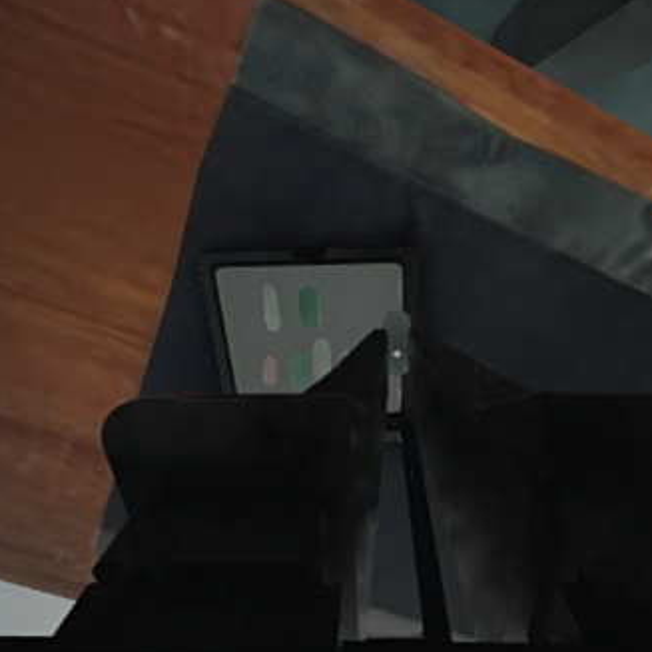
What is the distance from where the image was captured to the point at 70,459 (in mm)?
218

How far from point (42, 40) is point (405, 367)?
0.179m

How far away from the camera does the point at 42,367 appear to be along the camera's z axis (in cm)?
19.2

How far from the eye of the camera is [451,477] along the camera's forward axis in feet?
0.226

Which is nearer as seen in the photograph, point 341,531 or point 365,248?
point 341,531

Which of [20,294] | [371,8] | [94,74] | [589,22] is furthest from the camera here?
[589,22]

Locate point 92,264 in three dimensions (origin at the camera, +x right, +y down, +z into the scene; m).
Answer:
(-0.102, -0.030, 0.163)

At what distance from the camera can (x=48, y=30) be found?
12.4 cm

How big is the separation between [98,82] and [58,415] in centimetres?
16.8

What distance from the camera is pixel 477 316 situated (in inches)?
5.82

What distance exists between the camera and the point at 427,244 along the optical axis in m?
0.137

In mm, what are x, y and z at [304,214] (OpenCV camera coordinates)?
(-6, -49, 139)

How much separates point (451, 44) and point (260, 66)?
0.234 feet

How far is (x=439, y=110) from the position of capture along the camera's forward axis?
0.376 ft

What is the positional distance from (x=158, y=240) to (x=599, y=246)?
0.637 feet

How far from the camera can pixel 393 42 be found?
0.354 feet

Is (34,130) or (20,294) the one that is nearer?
(34,130)

